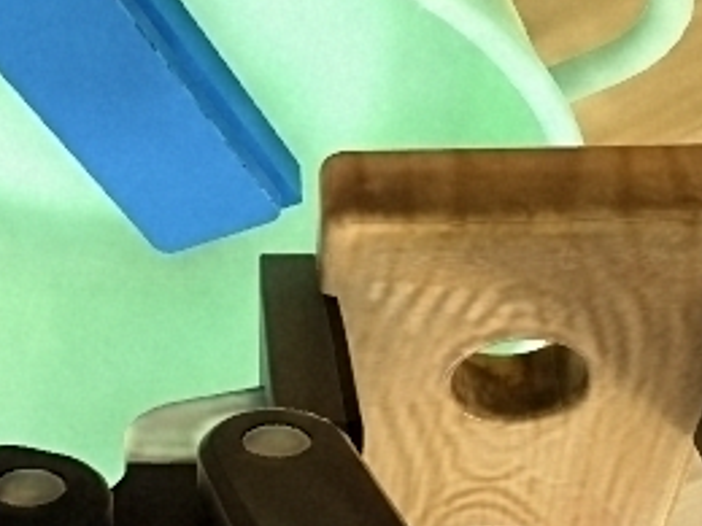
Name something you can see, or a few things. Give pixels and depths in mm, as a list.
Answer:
- blue rectangular block (79, 20): 267 mm

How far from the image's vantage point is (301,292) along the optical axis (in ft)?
0.51

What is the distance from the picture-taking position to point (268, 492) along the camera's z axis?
0.383ft

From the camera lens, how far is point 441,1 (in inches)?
8.47

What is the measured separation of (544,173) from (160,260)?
19.4 centimetres

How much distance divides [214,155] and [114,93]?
0.078 ft

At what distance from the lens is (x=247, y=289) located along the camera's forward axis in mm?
332

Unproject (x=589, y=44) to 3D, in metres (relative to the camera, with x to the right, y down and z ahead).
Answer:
(0.043, -0.039, 0.304)

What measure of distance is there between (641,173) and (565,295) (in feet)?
0.04

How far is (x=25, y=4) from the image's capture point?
263 millimetres

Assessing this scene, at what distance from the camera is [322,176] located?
0.15 m

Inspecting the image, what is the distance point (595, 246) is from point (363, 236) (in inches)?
0.82

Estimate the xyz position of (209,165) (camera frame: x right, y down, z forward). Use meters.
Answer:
(-0.026, -0.018, 0.298)

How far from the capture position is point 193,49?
28.2 cm

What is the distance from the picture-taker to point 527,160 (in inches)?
5.99
